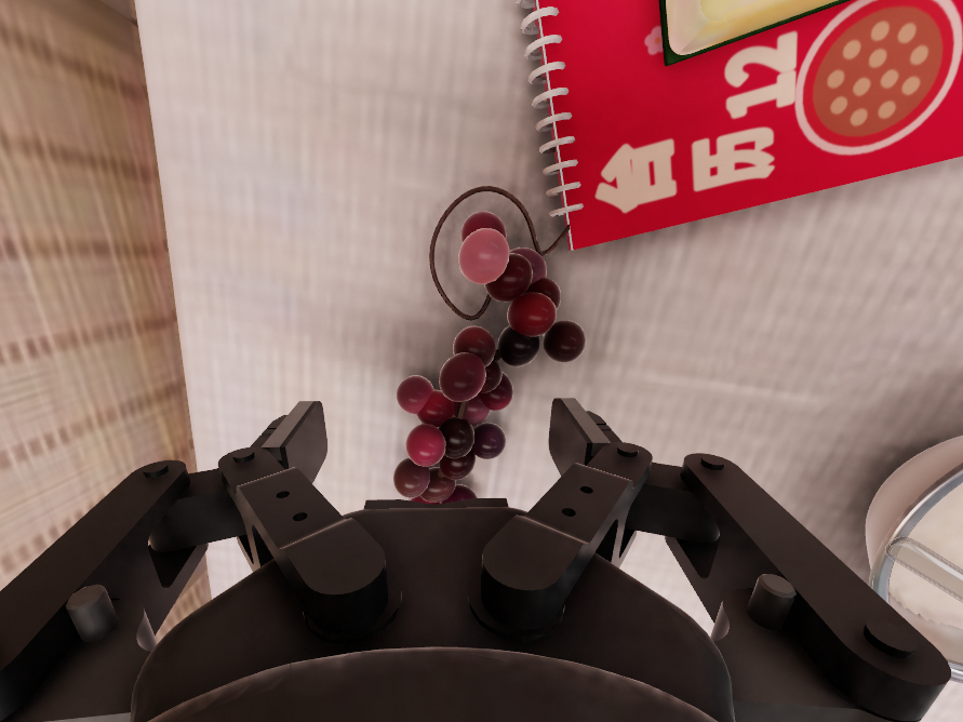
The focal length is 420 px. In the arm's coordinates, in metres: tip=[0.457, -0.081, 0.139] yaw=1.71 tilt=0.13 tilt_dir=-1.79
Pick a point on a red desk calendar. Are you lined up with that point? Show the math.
Red desk calendar: at (914, 34)
Spot straight below the gripper: (453, 375)
Error right in the image ≈ 0.154 m
Error up in the image ≈ 0.123 m
Image right, in the arm's axes = (cos(yaw), sin(yaw)) = (cos(1.71), sin(1.71)) = (-0.139, 0.990)
Image up, in the arm's axes = (-sin(yaw), cos(yaw)) = (-0.990, -0.139)
Move = error right * image right + error up * image up = 0.154 * (-0.139, 0.990) + 0.123 * (-0.990, -0.139) = (-0.143, 0.135) m
New position = tip + move = (0.457, -0.081) + (-0.143, 0.135) = (0.314, 0.054) m
Distance to move = sqrt((-0.143)^2 + 0.135^2) = 0.197 m
Lined up (within 0.02 m)? 0.197 >= 0.02, so no
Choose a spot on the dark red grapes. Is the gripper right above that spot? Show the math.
Dark red grapes: at (489, 256)
Spot straight below the gripper: (453, 375)
Error right in the image ≈ 0.018 m
Error up in the image ≈ 0.056 m
Image right, in the arm's axes = (cos(yaw), sin(yaw)) = (cos(1.71), sin(1.71)) = (-0.139, 0.990)
Image up, in the arm's axes = (-sin(yaw), cos(yaw)) = (-0.990, -0.139)
Move = error right * image right + error up * image up = 0.018 * (-0.139, 0.990) + 0.056 * (-0.990, -0.139) = (-0.058, 0.010) m
New position = tip + move = (0.457, -0.081) + (-0.058, 0.010) = (0.399, -0.071) m
Distance to move = sqrt((-0.058)^2 + 0.010^2) = 0.059 m
Lined up (within 0.02 m)? 0.059 >= 0.02, so no
